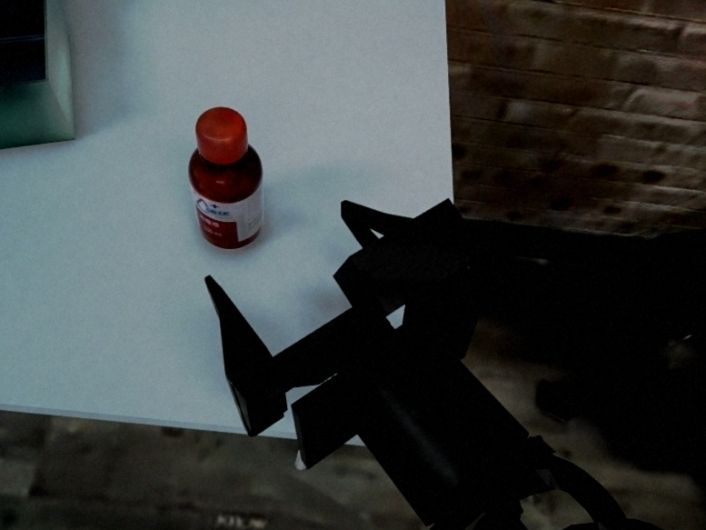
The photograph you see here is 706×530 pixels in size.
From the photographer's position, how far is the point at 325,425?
9.77 inches

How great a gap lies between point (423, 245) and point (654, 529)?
0.128m

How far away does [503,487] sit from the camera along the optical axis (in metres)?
0.202

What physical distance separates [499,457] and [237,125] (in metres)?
0.215

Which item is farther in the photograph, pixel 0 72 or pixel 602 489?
pixel 0 72

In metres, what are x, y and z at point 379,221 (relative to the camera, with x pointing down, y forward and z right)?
(-0.023, 0.297, 0.013)

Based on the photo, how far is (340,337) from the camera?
0.245 m

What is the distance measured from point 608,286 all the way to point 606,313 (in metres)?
0.047

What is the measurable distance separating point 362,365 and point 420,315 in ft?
0.189

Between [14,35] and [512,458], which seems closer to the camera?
[512,458]

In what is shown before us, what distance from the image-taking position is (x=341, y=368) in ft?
0.769

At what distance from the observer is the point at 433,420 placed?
227mm

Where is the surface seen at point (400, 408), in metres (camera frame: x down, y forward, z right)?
(0.058, 0.233, 0.019)

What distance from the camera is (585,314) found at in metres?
1.011

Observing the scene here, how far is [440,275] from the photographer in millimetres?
184

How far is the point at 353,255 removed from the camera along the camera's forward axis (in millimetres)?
179

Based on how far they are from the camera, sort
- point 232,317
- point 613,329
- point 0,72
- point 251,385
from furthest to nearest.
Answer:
point 613,329 → point 0,72 → point 232,317 → point 251,385

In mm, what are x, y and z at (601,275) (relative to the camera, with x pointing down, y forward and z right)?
(16, 992, 424)

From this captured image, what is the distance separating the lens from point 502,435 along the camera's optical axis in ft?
0.736

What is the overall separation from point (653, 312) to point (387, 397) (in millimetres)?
881

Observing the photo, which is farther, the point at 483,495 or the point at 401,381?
the point at 401,381

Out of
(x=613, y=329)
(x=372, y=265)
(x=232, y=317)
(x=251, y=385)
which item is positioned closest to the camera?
(x=372, y=265)

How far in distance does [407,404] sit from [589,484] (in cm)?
6.9
